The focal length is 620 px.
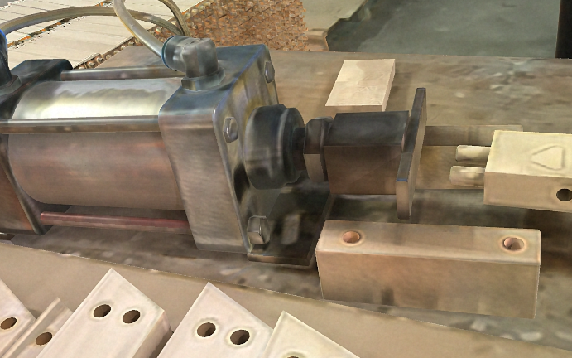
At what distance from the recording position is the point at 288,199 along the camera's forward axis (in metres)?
0.400

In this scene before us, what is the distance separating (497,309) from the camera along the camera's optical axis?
0.986 ft

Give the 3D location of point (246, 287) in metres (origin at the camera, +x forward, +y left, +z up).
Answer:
(0.337, 0.022, -0.060)

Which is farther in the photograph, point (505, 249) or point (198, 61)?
point (198, 61)

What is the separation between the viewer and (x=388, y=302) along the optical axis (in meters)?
0.318

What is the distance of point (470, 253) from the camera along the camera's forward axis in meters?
0.292

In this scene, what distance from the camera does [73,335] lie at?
0.268 m

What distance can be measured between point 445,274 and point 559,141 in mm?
95

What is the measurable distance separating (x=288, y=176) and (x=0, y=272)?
0.191 m

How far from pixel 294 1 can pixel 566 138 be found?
147.8 cm

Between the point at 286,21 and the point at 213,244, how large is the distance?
1.430 meters

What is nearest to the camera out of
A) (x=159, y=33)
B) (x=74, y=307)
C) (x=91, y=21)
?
(x=74, y=307)

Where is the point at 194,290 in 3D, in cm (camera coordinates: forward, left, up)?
(34.1, 5.1, -6.2)

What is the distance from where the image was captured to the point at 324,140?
0.341m

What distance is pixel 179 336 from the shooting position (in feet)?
0.849

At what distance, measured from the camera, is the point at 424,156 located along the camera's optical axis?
384 mm

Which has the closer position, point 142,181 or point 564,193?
point 564,193
